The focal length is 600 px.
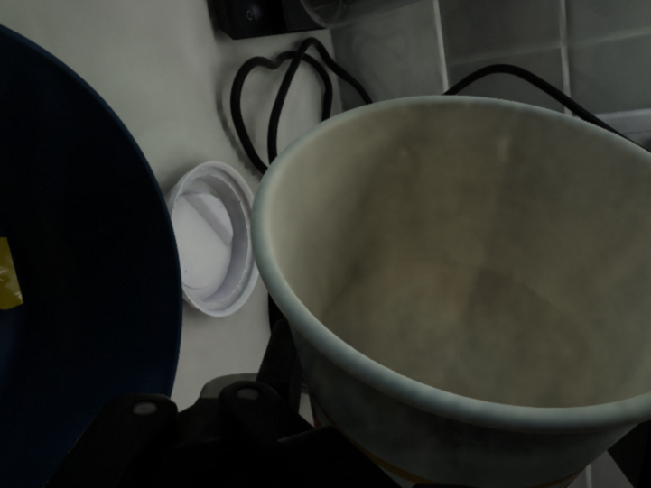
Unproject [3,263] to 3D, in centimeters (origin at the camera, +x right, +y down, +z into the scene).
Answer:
(-12.8, 0.8, 24.0)

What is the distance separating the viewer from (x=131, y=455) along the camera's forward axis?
9.7cm

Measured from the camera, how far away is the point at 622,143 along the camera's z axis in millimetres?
130

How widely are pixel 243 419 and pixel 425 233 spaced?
0.258 feet

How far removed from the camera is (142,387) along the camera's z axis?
0.241m

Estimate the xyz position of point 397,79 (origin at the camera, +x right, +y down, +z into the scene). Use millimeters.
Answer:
(67, -153, 554)

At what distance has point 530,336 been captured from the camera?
16.8 centimetres

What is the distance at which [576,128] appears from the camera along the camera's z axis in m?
0.136

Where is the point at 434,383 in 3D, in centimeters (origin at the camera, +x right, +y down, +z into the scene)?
(3.7, 4.7, 20.0)

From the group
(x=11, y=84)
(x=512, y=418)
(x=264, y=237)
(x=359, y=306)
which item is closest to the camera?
(x=512, y=418)

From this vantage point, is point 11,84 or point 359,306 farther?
point 11,84

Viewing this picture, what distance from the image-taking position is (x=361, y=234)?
155 mm

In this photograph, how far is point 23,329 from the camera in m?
0.251

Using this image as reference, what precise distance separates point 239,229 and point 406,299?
9.45 inches

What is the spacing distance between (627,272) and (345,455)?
82mm

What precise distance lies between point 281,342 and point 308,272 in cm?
1.8

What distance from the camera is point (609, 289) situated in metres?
0.140

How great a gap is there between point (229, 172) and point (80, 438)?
28.6cm

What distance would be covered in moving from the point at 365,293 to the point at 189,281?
0.697ft

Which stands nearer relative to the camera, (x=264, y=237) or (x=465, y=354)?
(x=264, y=237)

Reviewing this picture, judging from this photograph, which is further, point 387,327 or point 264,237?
point 387,327

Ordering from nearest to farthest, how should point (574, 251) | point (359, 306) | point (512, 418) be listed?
point (512, 418) < point (574, 251) < point (359, 306)

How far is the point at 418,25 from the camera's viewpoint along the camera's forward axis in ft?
1.735
